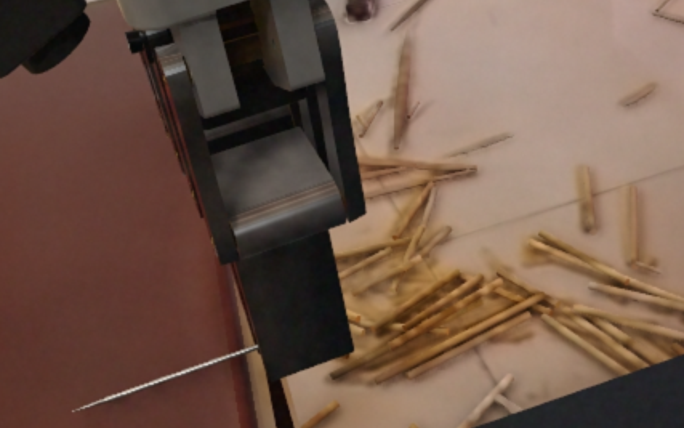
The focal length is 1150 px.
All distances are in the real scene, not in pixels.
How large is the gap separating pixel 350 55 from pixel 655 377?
35.06 inches

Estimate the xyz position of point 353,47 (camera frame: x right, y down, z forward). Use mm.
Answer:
(14, -202, 1382)

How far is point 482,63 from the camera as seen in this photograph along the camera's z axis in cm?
129.5

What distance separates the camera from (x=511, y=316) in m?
0.946

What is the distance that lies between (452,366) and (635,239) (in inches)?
8.13

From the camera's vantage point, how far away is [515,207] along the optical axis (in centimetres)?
106.5

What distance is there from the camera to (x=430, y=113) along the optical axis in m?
1.228

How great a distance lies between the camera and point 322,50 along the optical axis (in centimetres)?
21.3

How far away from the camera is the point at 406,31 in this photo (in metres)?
1.392

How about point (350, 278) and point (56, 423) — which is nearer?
point (56, 423)

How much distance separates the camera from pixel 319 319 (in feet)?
0.947

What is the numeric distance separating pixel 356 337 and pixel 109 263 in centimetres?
62.7

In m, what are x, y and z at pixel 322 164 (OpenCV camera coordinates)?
(-0.004, -0.011, 0.248)

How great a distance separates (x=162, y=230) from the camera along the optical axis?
353mm

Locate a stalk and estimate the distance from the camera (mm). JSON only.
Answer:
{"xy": [595, 331], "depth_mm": 906}

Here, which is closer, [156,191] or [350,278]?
[156,191]

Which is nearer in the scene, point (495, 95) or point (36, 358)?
point (36, 358)

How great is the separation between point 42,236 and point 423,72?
3.189 ft
